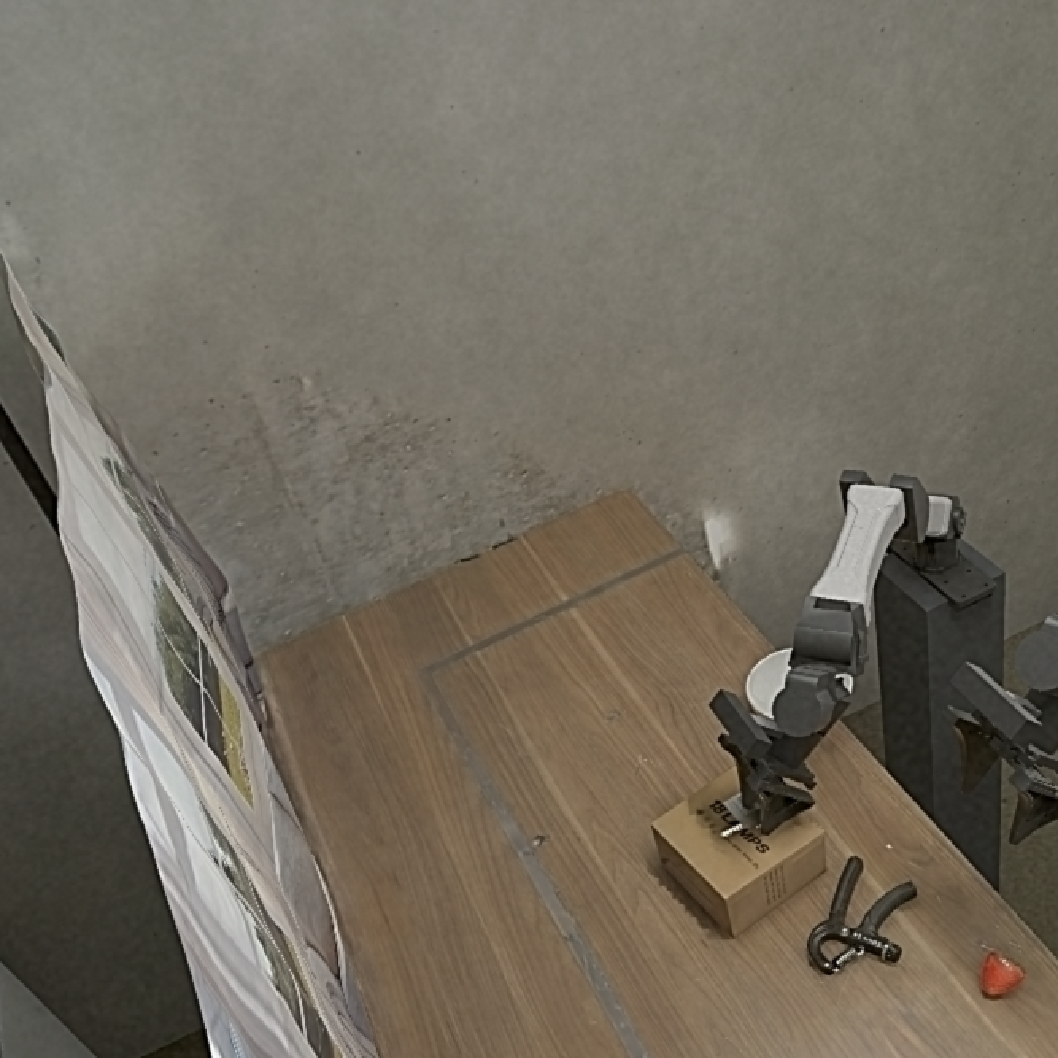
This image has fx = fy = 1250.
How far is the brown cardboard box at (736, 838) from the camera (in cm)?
151.6
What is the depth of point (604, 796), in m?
1.733
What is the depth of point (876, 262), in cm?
219.3
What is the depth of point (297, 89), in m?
1.683
